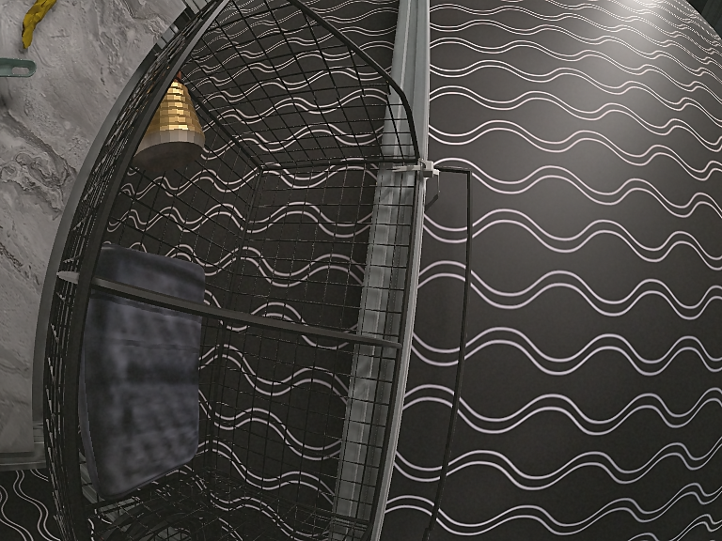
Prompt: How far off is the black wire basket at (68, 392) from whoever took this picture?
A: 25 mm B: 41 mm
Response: B

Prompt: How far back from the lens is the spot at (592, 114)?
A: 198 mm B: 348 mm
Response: A

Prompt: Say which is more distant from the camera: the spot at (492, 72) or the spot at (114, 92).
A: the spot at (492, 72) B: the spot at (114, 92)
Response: B

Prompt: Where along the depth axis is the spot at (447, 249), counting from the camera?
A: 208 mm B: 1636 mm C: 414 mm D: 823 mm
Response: A

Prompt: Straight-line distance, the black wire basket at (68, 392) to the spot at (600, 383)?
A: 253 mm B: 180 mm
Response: A

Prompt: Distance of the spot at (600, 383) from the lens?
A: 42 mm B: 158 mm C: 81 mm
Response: B

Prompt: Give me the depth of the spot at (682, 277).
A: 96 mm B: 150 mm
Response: B

